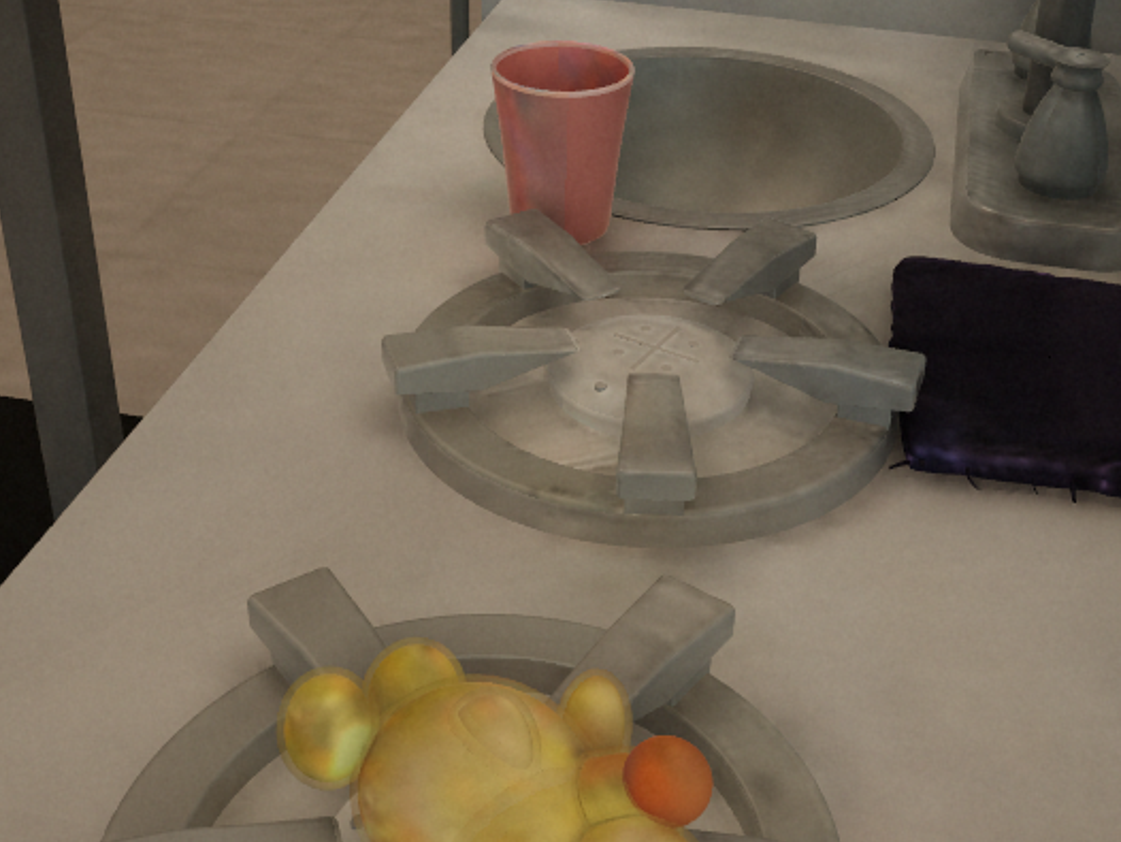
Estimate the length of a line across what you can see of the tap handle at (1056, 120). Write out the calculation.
Real size ≈ 4.8 cm
Opposite edges: (1055, 198), (1058, 45)
Size in pixels = √((1058 - 1055)² + (198 - 45)²) = 153 px
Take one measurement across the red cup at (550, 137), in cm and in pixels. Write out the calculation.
Real size ≈ 3.6 cm
Opposite edges: (501, 130), (620, 149)
Size in pixels = √((620 - 501)² + (149 - 130)²) = 121 px
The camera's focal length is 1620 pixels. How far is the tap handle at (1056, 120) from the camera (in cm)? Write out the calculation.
Distance from the camera = focal length × real size / size in pixels = 1620 × 4.8 / 153 = 50.8 cm
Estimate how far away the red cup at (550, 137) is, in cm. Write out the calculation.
Distance from the camera = focal length × real size / size in pixels = 1620 × 3.6 / 121 = 48.2 cm
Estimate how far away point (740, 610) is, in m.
0.358
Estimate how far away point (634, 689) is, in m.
0.302
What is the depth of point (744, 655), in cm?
34.5
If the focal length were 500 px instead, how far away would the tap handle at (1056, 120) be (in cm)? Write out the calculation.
Distance from the camera = focal length × real size / size in pixels = 500 × 4.8 / 153 = 15.7 cm
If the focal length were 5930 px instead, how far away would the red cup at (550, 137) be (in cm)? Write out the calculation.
Distance from the camera = focal length × real size / size in pixels = 5930 × 3.6 / 121 = 176.4 cm
